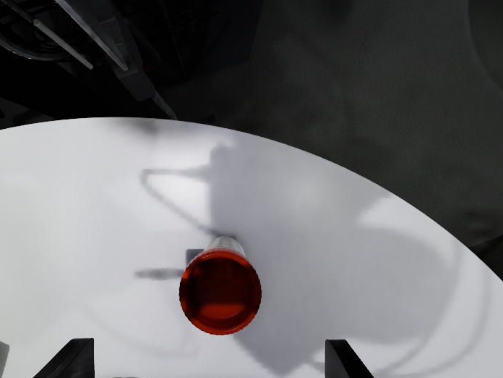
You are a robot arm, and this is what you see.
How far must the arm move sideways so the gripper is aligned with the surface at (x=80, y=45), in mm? 132mm to the left, approximately.
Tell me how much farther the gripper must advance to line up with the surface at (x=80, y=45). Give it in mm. 86mm along the approach axis.
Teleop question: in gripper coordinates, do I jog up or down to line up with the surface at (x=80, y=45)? Move up.
